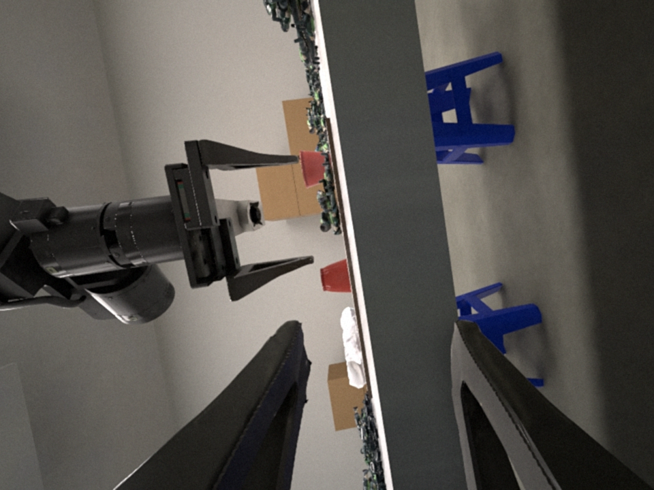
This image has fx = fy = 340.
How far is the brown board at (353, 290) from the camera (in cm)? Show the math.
Physical size ~ 16.6 cm
Edge pixels: (327, 117), (370, 398)
Apparent size = sqrt((370 - 327)**2 + (398 - 117)**2) = 284 px
Depth = focal length * physical size / apparent size = 340 * 16.6 / 284 = 19.9 cm
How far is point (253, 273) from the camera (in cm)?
28.8
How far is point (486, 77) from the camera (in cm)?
150.1
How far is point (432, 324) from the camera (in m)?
0.11
